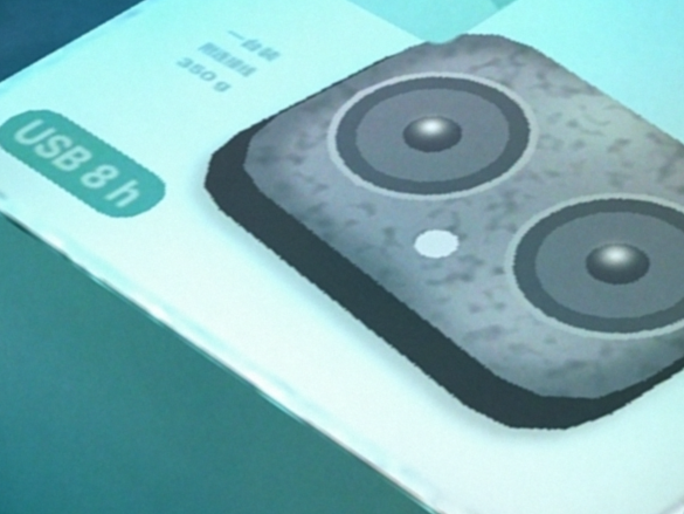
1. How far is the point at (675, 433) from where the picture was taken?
About 15 inches
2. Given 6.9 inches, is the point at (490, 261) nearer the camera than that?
No
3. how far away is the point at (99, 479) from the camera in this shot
About 18 inches
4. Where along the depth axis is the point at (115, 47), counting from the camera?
About 18 inches
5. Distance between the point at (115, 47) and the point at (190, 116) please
About 1 inch
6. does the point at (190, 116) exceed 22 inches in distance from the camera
No
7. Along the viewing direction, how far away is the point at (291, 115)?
About 17 inches
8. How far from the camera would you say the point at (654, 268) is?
About 16 inches
